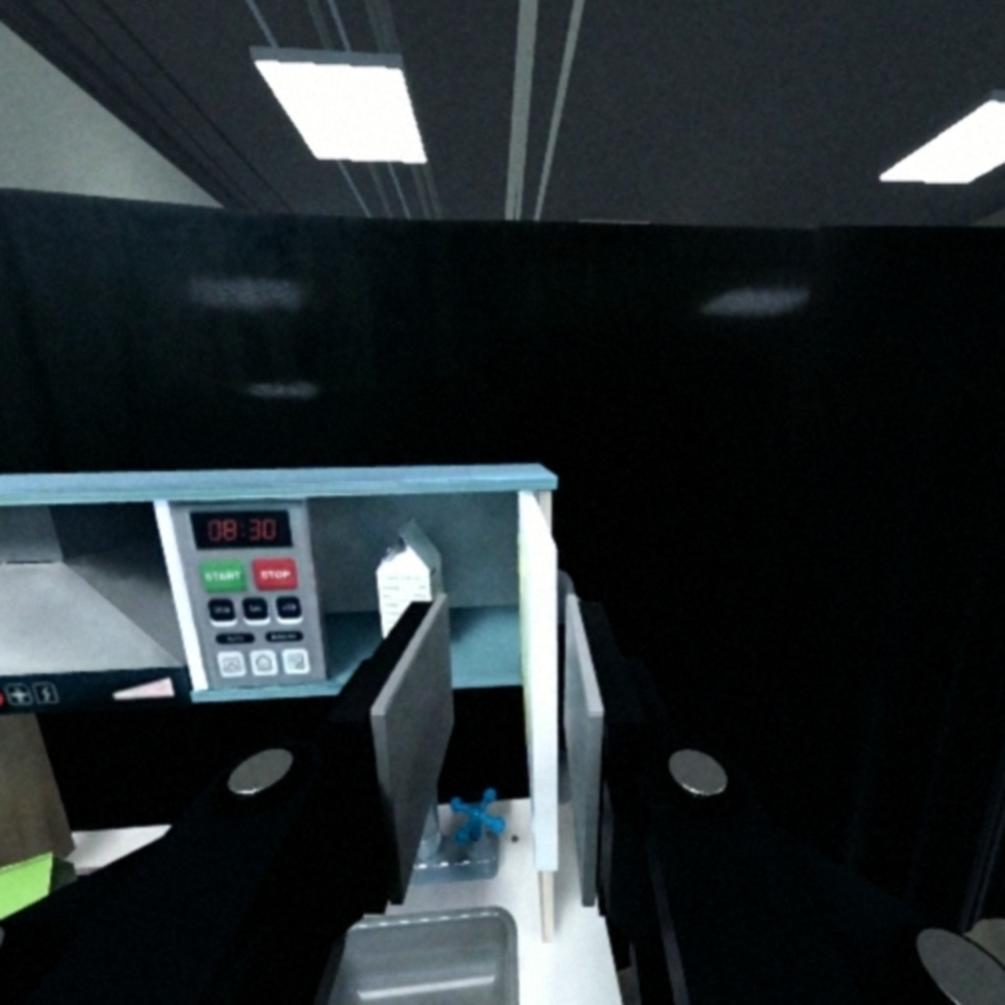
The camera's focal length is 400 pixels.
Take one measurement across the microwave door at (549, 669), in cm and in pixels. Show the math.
Physical size ~ 13.1 cm
Edge pixels: (546, 527), (555, 871)
Size in the image = sqrt((555 - 546)**2 + (871 - 527)**2) = 344 px
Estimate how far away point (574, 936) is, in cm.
34.4
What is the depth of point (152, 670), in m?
0.267
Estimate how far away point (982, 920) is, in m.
1.023
